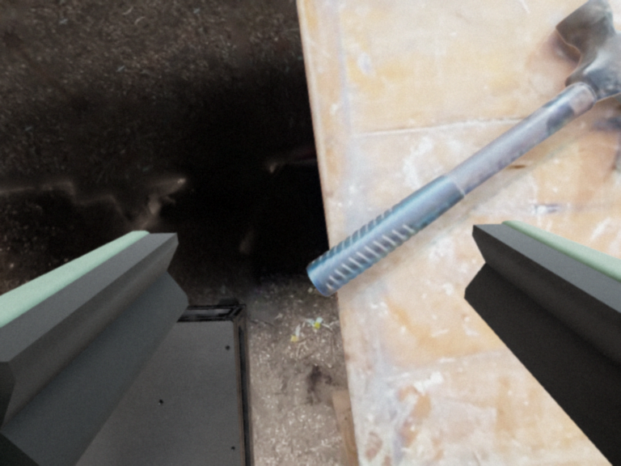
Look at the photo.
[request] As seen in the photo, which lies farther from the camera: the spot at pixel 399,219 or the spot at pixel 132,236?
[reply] The spot at pixel 399,219.
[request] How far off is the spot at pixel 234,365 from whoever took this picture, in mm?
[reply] 715 mm.
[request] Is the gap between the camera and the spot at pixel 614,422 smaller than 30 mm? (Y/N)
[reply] N.
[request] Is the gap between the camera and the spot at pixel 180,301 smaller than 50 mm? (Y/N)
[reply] N.
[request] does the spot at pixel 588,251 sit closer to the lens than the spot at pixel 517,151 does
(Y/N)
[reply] Y.
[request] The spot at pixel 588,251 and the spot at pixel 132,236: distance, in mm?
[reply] 98 mm.
